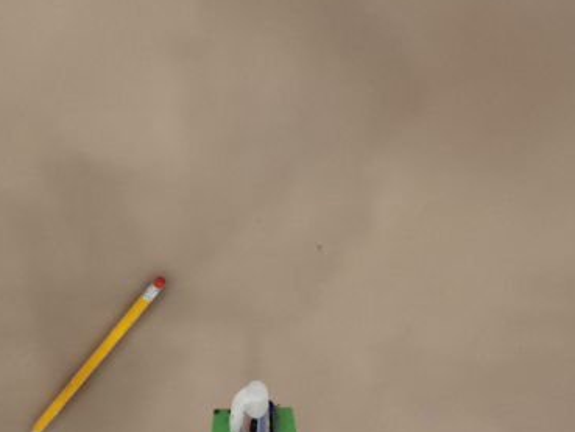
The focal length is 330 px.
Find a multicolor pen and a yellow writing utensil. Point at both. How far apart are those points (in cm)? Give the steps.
Multicolor pen: at (251, 407), depth ≈ 10.1 cm
Yellow writing utensil: at (50, 415), depth ≈ 24.7 cm
Offset in the image plane ≈ 18.0 cm
Depth offset = 24.7 − 10.1 = 14.6 cm
Total distance = √(offset in the image plane² + depth offset²) = √(18.0² + 14.6²) = 23.2 cm
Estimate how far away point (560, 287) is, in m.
0.222
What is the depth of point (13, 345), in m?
0.237
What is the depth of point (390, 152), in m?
0.194
